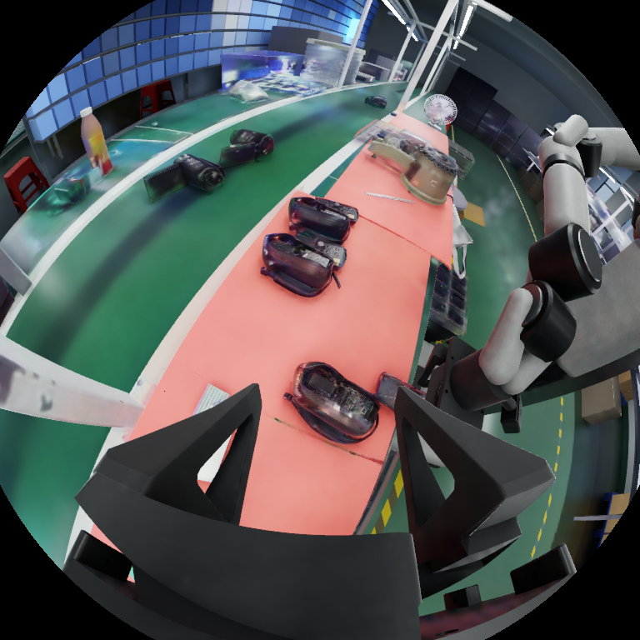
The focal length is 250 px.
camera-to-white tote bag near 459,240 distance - 0.86 m.
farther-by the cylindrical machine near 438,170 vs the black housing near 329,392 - 0.21 m.
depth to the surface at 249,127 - 0.60 m.
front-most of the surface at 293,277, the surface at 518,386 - The surface at 518,386.
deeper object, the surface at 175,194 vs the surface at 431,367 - The surface at 175,194.
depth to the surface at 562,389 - 0.39 m.
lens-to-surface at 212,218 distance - 0.40 m.
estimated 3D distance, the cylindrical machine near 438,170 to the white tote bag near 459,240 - 0.48 m.
